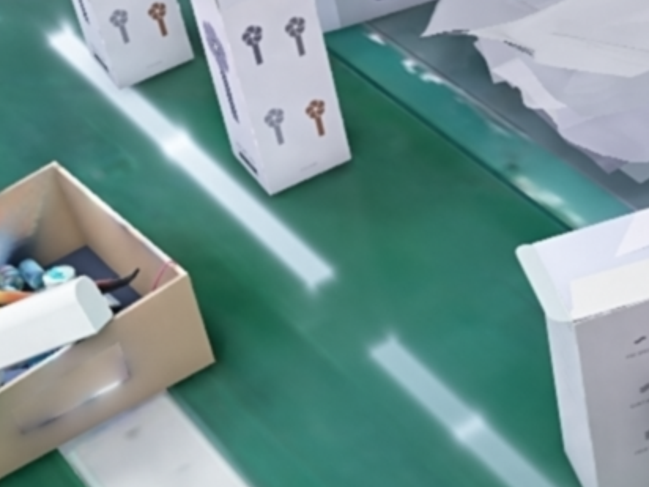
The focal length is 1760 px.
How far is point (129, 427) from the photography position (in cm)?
116.8

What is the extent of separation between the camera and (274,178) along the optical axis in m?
1.345

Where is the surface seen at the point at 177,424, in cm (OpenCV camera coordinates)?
(-9.7, 11.9, 116.2)

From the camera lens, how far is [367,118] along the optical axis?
140.9cm

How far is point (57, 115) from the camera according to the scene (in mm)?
1501

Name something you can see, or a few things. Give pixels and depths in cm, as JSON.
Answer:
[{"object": "brown box", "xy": [74, 213], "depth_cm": 131.1}, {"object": "white carton", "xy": [623, 415], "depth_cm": 97.1}]

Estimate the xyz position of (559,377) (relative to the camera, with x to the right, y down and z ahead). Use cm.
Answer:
(13.7, 7.8, 101.9)

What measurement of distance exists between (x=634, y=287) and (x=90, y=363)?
0.385m

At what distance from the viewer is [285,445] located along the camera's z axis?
113.2 centimetres

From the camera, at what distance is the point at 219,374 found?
3.935ft

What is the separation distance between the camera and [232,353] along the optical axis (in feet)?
3.983

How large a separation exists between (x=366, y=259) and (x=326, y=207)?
76mm

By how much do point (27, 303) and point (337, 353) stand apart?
209 mm

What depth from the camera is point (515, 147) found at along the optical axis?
133.2cm
